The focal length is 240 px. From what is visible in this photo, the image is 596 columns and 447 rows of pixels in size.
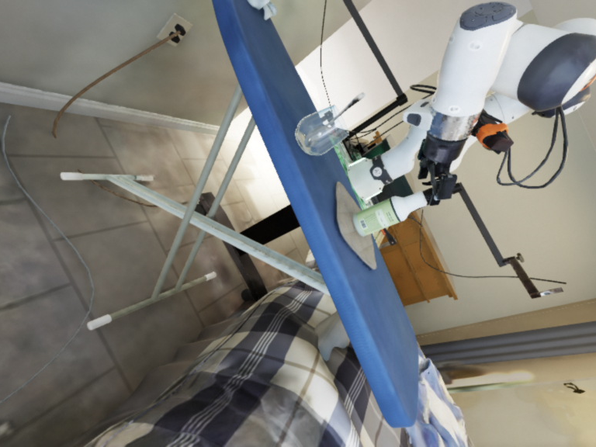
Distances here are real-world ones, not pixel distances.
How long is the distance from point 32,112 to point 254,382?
1243 mm

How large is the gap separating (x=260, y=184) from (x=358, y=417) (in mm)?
1596

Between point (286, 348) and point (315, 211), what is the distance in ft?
1.318

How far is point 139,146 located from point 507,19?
4.767 ft

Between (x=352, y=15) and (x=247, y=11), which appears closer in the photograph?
(x=247, y=11)

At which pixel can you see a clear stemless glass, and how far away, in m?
(316, 136), 0.510 m

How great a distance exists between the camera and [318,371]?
0.599 m

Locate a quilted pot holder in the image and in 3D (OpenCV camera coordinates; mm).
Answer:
(363, 253), at (173, 78, 599)

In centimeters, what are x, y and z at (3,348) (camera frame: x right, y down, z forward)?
(-76.3, 33.2, 77.0)

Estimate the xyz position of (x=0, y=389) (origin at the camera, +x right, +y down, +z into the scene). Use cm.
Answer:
(-73.8, 42.4, 73.8)

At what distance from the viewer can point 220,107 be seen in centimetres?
151.3

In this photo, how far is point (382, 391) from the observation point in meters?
0.464

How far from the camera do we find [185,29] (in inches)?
38.15

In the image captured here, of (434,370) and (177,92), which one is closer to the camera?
(434,370)

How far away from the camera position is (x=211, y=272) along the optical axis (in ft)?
4.308

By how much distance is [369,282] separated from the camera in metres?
0.576

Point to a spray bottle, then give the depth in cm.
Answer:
(374, 223), 59.5 cm

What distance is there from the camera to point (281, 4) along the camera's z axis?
39.55 inches

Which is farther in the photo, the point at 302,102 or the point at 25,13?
the point at 25,13

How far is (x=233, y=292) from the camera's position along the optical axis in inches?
53.39
